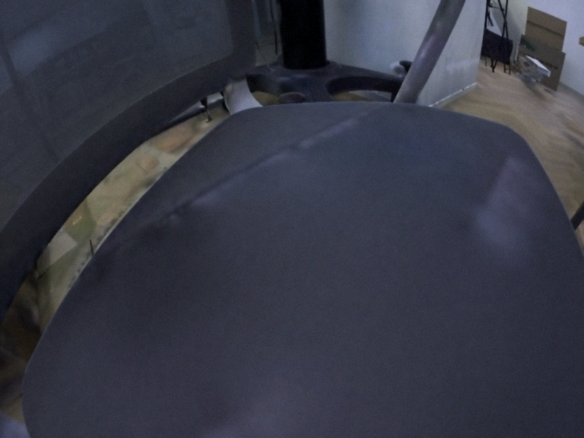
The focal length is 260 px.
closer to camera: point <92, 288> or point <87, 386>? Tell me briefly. Of point <92, 288> and point <87, 386>, the shallower in depth is point <87, 386>.
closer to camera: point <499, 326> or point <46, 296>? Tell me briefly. Of point <499, 326> and point <46, 296>, the shallower in depth is point <499, 326>.
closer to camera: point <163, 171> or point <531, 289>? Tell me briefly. Of point <163, 171> and point <531, 289>, the shallower in depth is point <531, 289>.
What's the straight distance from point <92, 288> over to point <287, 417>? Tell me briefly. Going straight from point <92, 288> to point <287, 417> covers 5.3 inches.
